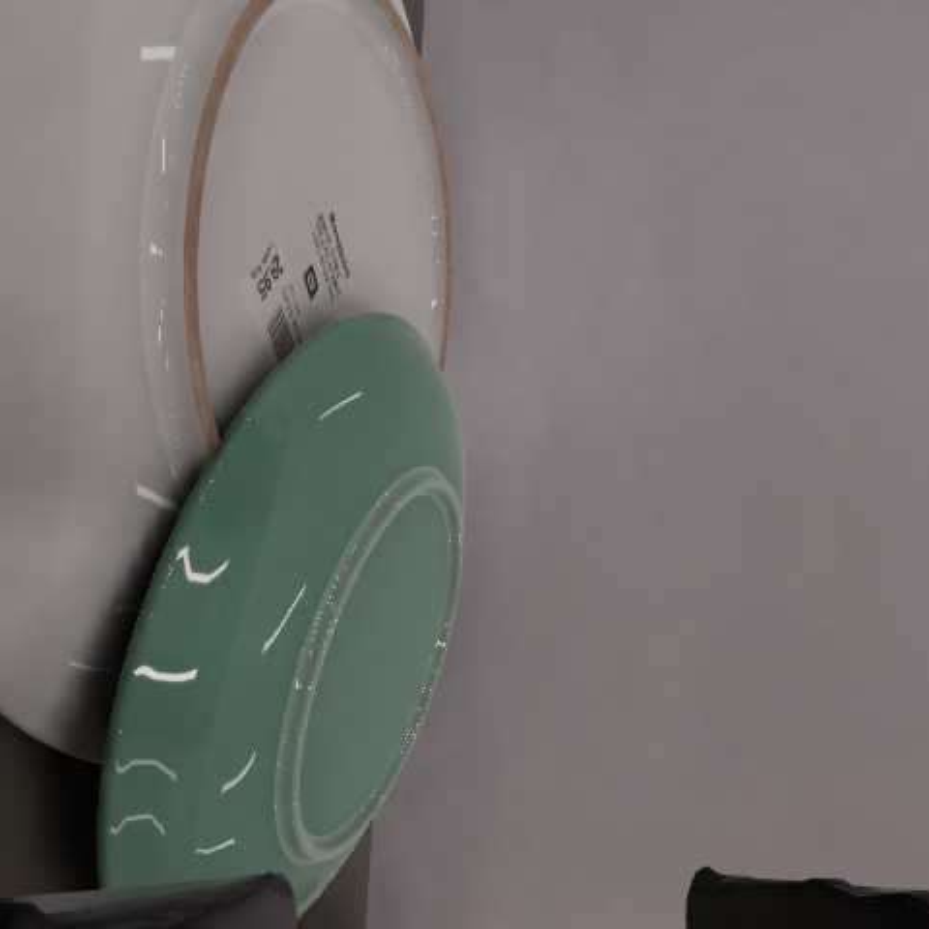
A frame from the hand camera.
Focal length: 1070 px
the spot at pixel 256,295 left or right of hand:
left
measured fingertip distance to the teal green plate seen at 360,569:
116 mm
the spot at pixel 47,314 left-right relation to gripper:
left
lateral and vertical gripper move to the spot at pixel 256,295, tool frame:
left by 39 mm / up by 24 mm
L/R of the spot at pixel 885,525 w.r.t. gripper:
right
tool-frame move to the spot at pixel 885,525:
right by 120 mm / down by 57 mm / forward by 189 mm
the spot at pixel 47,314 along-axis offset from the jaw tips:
76 mm
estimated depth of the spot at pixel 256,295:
201 mm
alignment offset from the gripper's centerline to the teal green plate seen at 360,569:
left by 20 mm / down by 29 mm
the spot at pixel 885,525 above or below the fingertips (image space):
above
